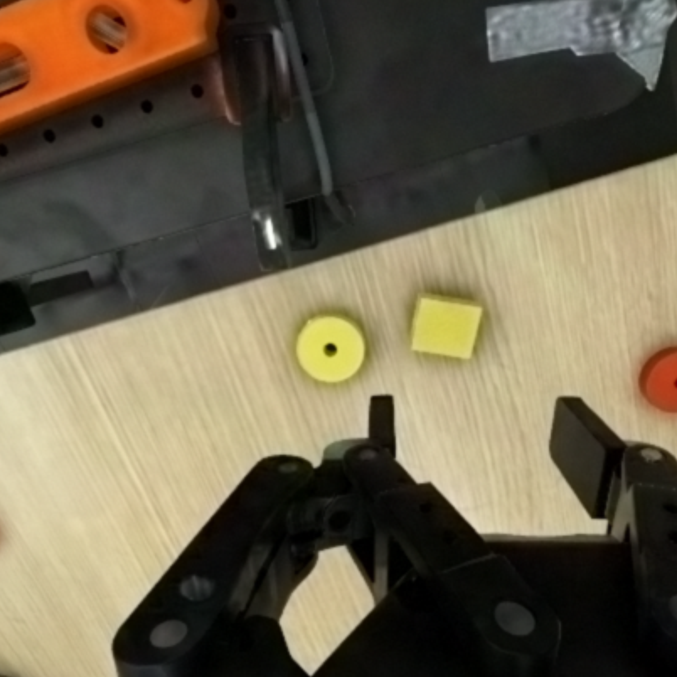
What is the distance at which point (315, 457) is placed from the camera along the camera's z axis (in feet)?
0.996

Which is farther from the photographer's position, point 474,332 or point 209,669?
point 474,332

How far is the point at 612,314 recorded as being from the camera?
270 mm

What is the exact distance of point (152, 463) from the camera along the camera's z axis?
1.026 ft

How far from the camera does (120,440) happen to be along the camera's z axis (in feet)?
1.019

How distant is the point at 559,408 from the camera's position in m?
0.154

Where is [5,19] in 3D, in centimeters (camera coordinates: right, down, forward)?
(-13.8, -12.9, 24.4)

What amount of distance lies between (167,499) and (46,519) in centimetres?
8.1

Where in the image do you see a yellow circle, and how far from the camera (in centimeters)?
(317, 335), 27.5 centimeters

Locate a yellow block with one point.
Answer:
(445,334)

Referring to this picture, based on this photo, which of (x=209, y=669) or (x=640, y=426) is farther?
(x=640, y=426)

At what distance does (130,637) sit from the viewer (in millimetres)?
70

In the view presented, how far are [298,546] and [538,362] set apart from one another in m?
0.208

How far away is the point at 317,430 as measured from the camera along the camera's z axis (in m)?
0.299

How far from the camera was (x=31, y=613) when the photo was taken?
1.141ft

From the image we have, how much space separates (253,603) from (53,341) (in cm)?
26.0

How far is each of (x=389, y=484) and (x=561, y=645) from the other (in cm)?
4.6

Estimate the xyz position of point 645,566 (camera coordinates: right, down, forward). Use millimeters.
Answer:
(48, 36, 73)
